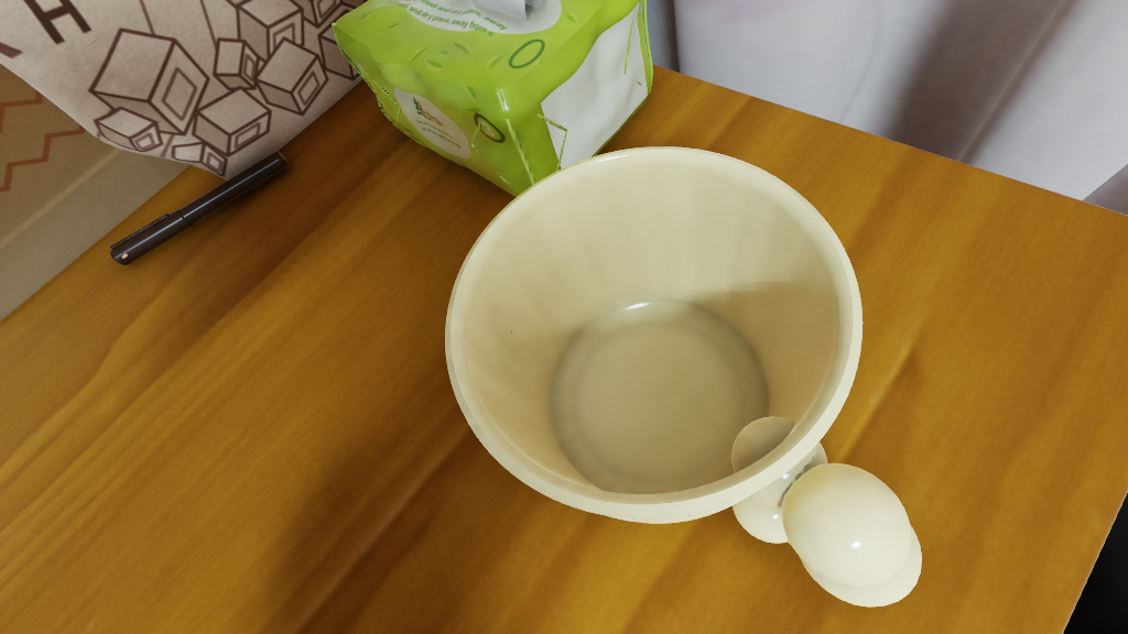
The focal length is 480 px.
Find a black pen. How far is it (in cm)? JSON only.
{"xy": [242, 181], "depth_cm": 29.6}
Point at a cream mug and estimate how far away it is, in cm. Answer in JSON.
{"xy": [709, 361], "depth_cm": 18.2}
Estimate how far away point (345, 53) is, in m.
0.255
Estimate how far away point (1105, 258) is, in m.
0.172
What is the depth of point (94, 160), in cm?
35.5
